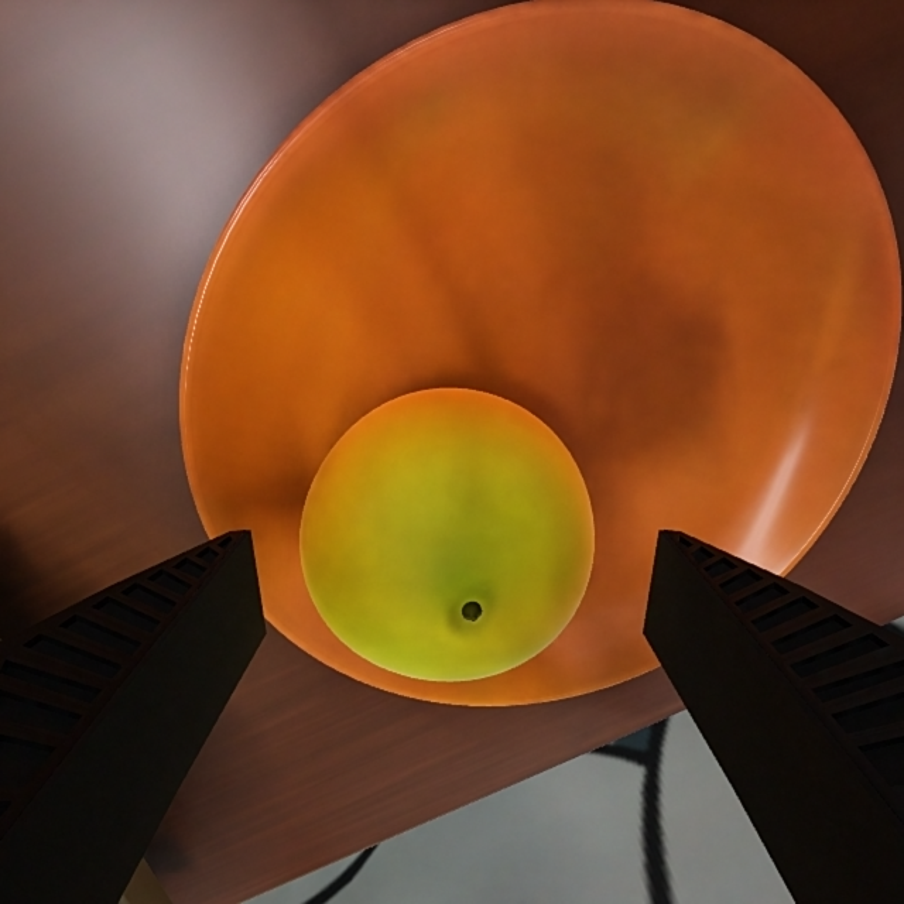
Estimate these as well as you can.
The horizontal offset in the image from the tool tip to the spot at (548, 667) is 3.6 cm to the right.
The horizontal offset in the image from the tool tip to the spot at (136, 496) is 9.6 cm to the left.
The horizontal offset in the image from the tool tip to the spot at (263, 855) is 9.2 cm to the left.
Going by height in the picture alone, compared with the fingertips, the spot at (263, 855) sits lower.
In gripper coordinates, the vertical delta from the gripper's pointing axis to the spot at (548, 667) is 7.4 cm down.
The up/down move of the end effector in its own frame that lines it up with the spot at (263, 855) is 20.0 cm down.
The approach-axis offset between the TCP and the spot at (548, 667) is 3.9 cm.
